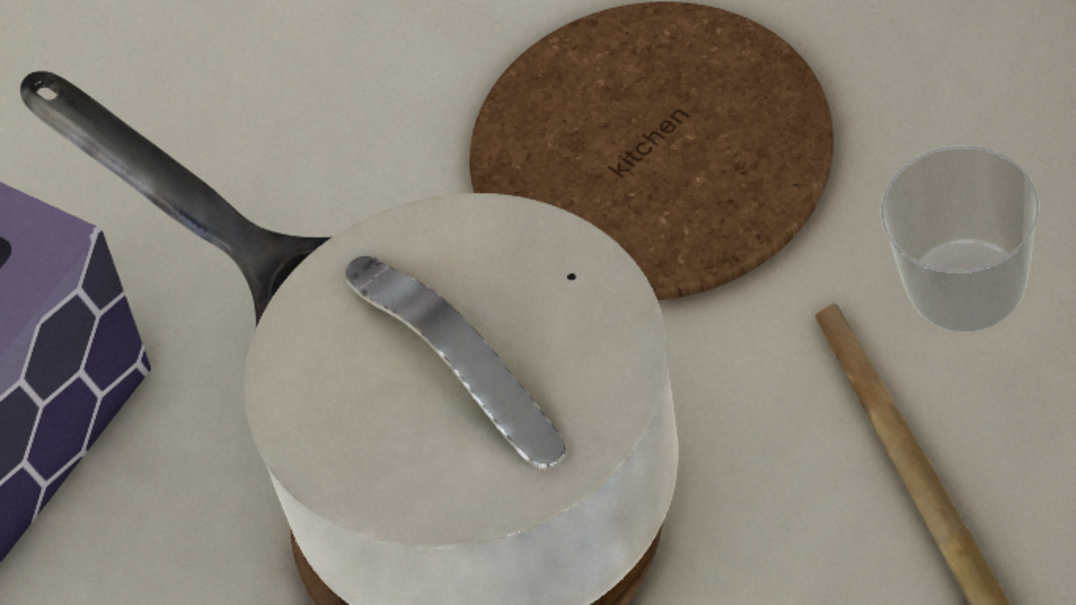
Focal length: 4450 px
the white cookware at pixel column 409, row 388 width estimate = 0.7 feet
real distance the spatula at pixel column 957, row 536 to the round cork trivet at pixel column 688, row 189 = 0.8 feet
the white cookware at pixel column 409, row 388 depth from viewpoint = 6.9 feet
